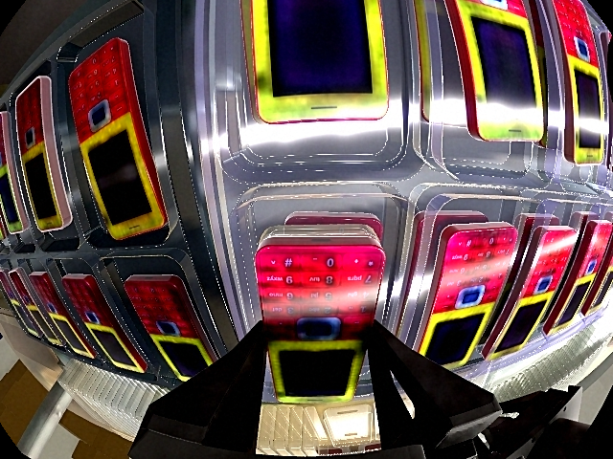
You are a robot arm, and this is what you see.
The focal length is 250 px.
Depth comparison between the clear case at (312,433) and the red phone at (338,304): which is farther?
the clear case
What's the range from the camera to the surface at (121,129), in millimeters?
104 millimeters
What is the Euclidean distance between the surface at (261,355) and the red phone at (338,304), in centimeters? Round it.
4 centimeters
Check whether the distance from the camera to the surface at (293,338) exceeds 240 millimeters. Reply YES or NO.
NO
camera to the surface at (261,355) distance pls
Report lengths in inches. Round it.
4 inches
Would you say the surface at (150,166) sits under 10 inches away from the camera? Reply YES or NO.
YES
